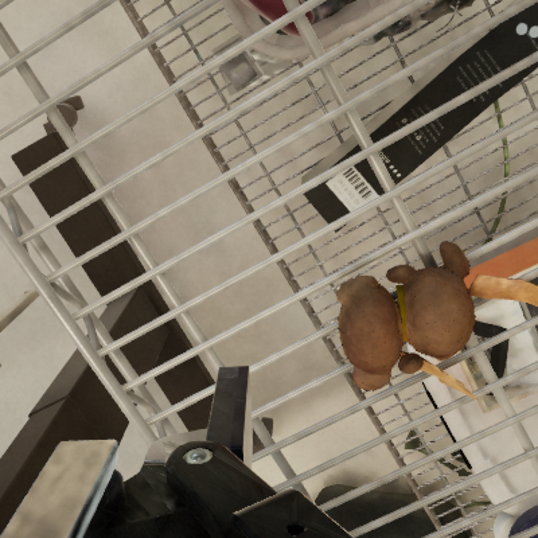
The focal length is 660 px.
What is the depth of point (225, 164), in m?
0.877
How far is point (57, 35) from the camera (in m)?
0.257
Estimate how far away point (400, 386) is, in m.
0.297
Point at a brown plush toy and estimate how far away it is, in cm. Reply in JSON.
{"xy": [381, 324], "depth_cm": 25.9}
